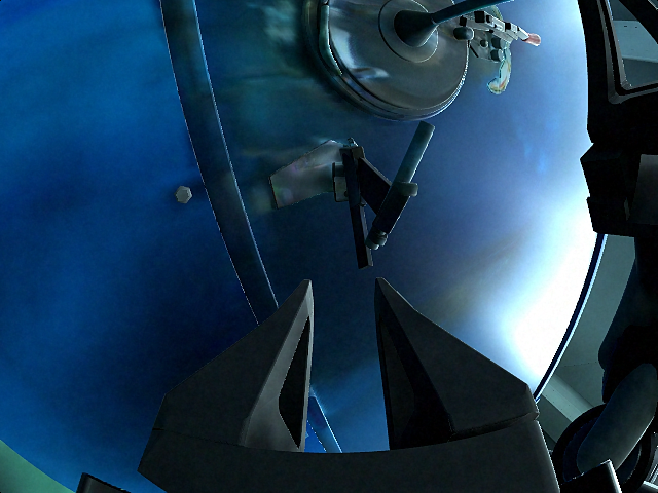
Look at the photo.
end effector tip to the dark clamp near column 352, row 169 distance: 0.08 metres
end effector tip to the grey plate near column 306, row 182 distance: 0.10 metres
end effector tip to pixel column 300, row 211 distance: 0.10 metres
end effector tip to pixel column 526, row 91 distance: 0.32 metres
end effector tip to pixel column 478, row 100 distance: 0.23 metres
